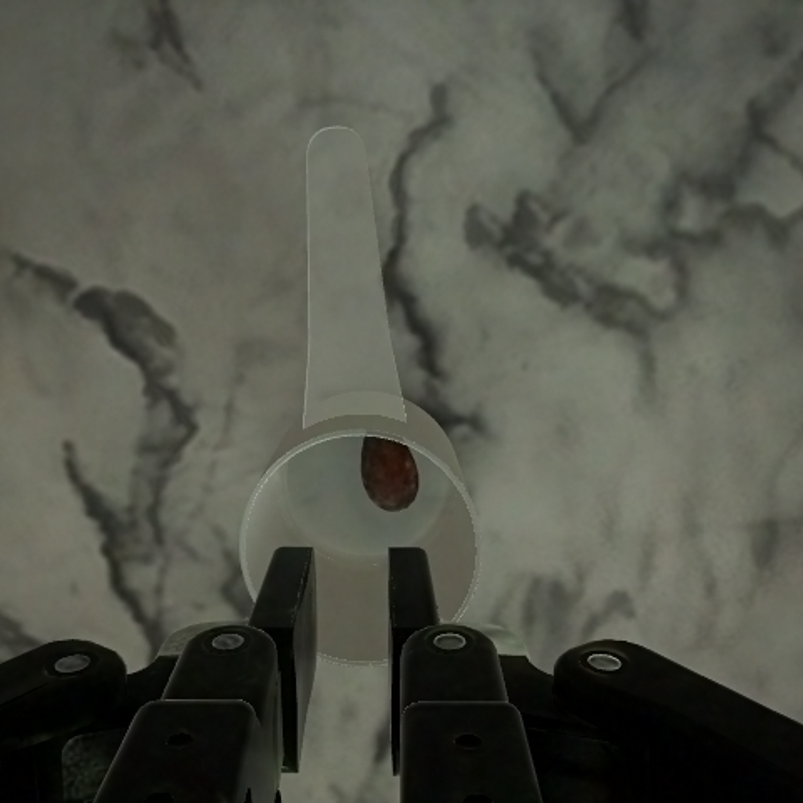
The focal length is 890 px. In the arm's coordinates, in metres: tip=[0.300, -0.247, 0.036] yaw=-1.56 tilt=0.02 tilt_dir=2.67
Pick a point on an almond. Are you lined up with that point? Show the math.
Almond: at (378, 472)
Spot straight below the gripper: (359, 502)
Offset right in the picture ≈ 0.004 m
Offset up in the picture ≈ 0.010 m
Picture right, in the arm's axes = (cos(yaw), sin(yaw)) = (cos(-1.56), sin(-1.56)) = (0.011, -1.000)
Picture up, in the arm's axes = (-sin(yaw), cos(yaw)) = (1.000, 0.011)
Move = offset right × picture right + offset up × picture up = 0.004 × (0.011, -1.000) + 0.010 × (1.000, 0.011) = (0.010, -0.004) m
Goal = tip + move = (0.300, -0.247) + (0.010, -0.004) = (0.310, -0.251) m
Distance to move = √(0.010² + (-0.004)²) = 0.011 m
Lined up (within 0.02 m)? 0.011 < 0.02, so yes
